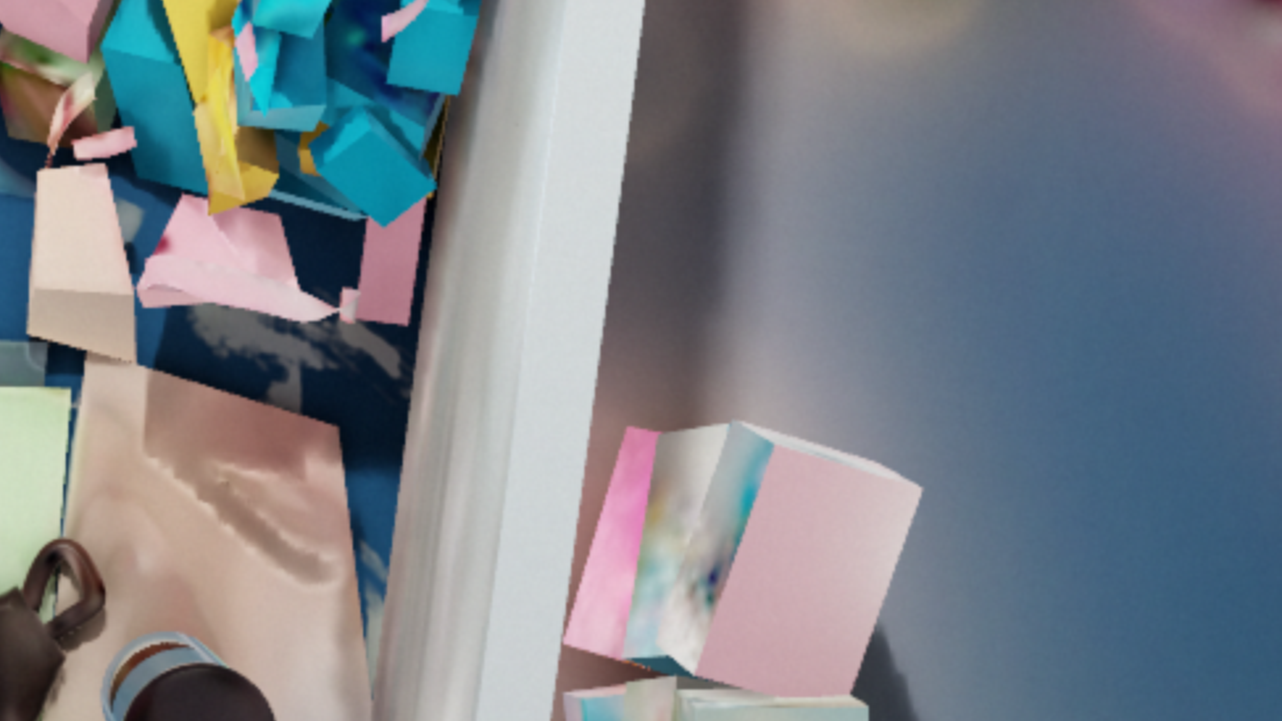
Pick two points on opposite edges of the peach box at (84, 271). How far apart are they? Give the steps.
True span ≈ 9.7 cm
Endpoints: (81, 346), (90, 166)
Span in the image = sqrt((90 - 81)^2 + (346 - 166)^2) = 180 px
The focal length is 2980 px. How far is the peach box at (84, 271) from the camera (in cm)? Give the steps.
Distance = focal length * true span / span in the image = 2980 * 9.7 / 180 = 160.6 cm
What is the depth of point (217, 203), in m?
1.48
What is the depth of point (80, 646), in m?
1.54
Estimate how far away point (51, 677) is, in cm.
152.2
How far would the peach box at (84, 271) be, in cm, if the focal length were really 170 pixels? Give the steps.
Distance = focal length * true span / span in the image = 170 * 9.7 / 180 = 9.2 cm
